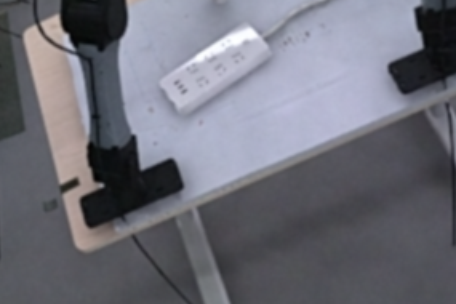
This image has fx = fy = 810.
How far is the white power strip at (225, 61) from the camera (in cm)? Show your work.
True size ≈ 23.2 cm
Endpoints: (170, 99), (267, 33)
Size in the image = √((267 - 170)² + (99 - 33)²) = 117 px
Distance = focal length · true size / size in the image = 810 · 23.2 / 117 = 160.6 cm
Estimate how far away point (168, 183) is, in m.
1.493
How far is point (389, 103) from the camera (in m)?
1.458
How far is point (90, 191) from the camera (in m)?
1.595
